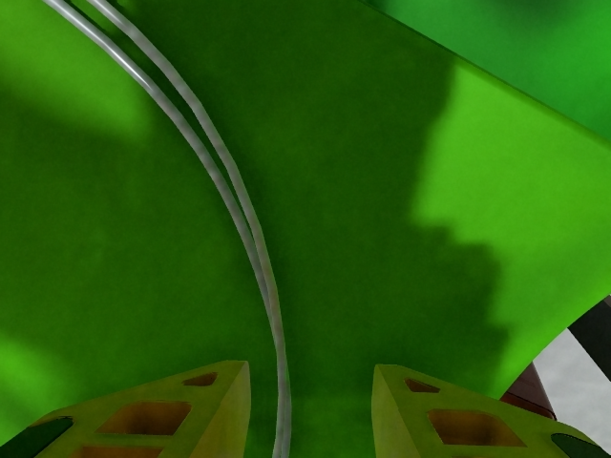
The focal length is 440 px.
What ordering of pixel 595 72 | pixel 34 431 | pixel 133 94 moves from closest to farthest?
pixel 34 431
pixel 133 94
pixel 595 72

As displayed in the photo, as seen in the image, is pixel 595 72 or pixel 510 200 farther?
pixel 595 72

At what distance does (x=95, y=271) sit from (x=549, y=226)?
0.099 meters

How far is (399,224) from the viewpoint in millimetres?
92

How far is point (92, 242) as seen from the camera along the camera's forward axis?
0.095m

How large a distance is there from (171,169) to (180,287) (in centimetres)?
2.9

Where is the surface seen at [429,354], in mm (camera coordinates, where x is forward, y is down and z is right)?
(107, 31, 30)

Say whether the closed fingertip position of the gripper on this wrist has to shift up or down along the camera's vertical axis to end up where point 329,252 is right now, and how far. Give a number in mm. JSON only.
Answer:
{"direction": "up", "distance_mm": 28}

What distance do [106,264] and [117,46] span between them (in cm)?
4.7

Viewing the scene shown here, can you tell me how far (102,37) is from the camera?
0.241ft

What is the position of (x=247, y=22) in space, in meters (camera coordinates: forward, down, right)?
(0.075, -0.036, -0.010)

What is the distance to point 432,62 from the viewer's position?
78mm

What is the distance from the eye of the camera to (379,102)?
8.1cm

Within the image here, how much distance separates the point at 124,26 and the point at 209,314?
0.063 meters

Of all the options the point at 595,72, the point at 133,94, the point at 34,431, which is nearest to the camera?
the point at 34,431

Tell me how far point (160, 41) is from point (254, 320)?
2.46 inches

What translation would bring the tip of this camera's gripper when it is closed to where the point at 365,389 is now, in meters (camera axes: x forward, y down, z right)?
(0.020, 0.009, 0.014)

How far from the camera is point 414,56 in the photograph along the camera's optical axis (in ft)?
0.253

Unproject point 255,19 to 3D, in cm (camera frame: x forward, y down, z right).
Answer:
(7.5, -3.6, -0.9)

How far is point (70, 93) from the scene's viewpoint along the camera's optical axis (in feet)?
0.266

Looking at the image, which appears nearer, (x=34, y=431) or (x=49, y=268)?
(x=34, y=431)

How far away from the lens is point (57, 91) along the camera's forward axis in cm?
8.1

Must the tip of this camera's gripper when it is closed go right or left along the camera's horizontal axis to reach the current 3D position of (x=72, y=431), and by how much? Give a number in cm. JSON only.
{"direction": "left", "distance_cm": 3.4}

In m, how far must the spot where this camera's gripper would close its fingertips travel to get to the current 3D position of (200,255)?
0.037

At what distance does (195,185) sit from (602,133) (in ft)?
0.381

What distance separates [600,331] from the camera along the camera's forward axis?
39.1 cm

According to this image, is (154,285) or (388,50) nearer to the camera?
(388,50)
